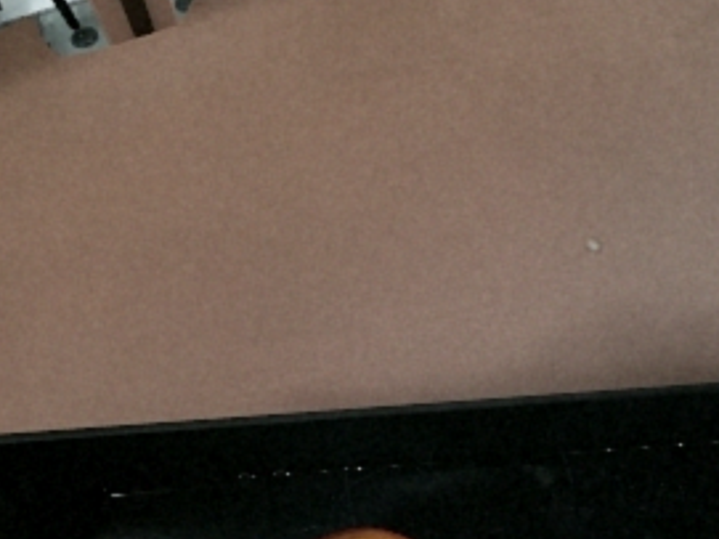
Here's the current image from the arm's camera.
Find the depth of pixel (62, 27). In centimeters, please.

31.0 centimeters.

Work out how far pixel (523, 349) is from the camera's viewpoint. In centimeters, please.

25.0 centimeters.

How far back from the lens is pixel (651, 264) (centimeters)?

27.0 centimeters.

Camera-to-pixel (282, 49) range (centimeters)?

31.1 centimeters.

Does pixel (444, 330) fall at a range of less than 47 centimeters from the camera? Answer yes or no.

Yes.

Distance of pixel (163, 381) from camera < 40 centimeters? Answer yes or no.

Yes.

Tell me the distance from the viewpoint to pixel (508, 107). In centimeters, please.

30.3 centimeters.

